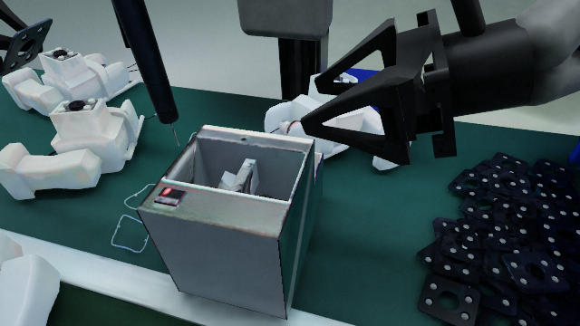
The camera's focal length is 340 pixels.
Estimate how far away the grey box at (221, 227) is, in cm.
36.8
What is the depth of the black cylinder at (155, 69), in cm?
44.9
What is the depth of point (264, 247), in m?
0.272
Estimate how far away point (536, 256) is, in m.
0.379
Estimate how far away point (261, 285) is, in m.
0.318
